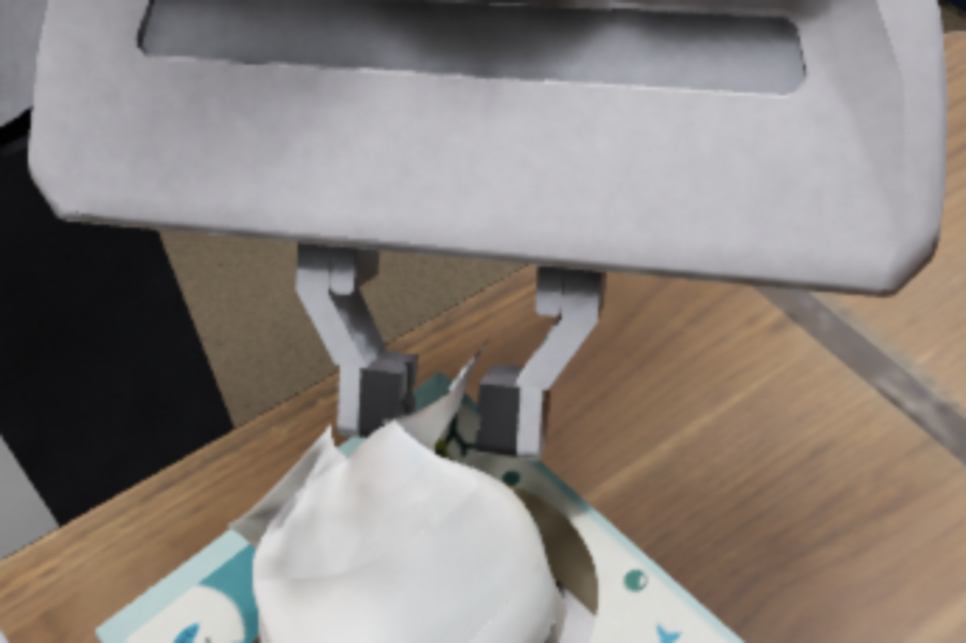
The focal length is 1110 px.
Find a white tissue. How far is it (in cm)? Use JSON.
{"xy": [329, 582], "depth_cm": 23.0}
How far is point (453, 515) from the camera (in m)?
0.234
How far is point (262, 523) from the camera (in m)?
0.239
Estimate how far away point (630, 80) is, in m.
0.230
